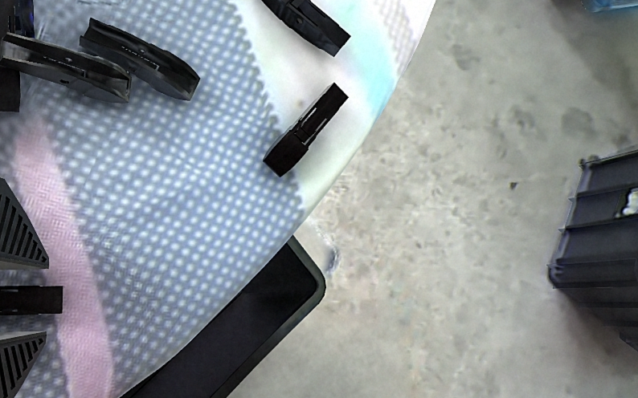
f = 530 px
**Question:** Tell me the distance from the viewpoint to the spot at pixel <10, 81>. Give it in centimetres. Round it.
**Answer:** 20 centimetres

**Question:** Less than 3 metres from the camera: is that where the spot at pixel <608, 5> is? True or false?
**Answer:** True

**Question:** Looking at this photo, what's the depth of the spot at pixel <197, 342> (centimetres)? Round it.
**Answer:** 96 centimetres

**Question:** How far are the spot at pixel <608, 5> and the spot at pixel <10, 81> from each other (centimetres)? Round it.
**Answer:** 173 centimetres

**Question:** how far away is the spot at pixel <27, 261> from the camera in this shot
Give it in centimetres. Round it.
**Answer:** 17 centimetres

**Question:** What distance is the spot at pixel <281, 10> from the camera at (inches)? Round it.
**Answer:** 11 inches

